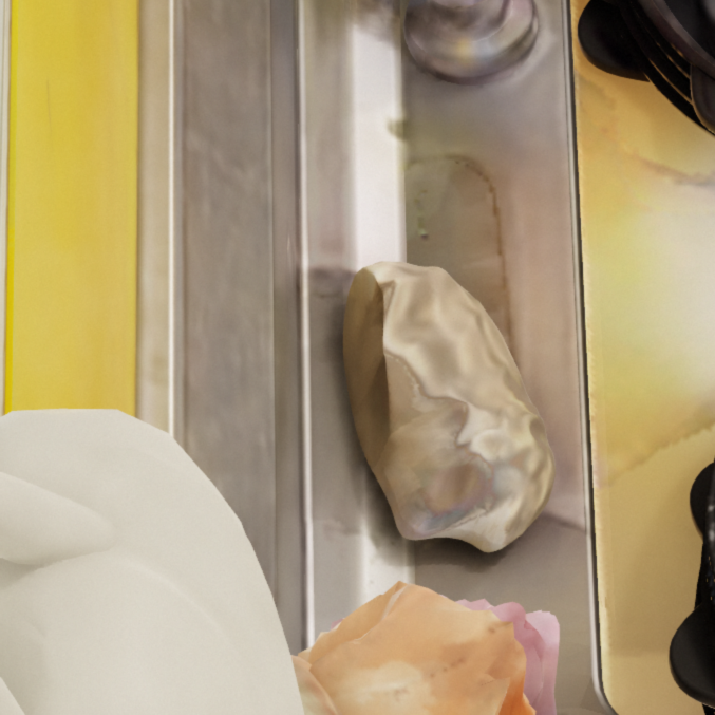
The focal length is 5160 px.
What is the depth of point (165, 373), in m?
1.38
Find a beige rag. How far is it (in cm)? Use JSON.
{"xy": [487, 487], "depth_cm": 147.8}
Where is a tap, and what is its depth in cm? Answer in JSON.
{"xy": [487, 12], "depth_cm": 157.4}
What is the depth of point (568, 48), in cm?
159.4
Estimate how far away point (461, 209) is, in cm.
156.3
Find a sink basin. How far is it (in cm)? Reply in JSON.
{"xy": [580, 322], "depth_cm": 154.3}
